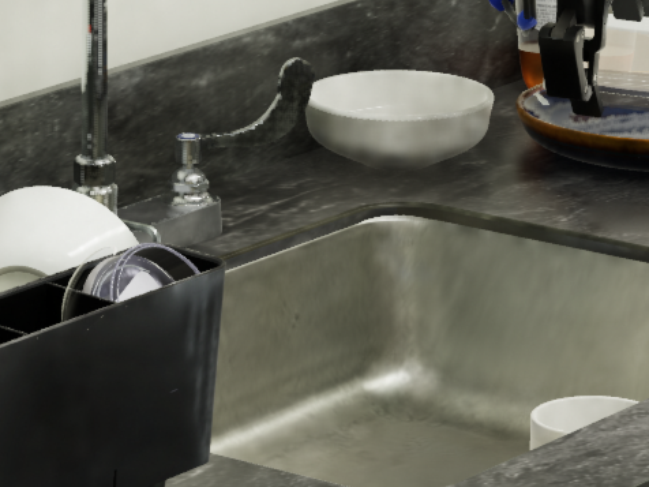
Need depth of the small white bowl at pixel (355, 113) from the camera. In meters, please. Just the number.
3.37

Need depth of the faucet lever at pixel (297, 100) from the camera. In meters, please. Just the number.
3.28

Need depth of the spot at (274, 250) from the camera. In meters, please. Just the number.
3.25

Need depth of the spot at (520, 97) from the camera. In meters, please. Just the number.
3.50

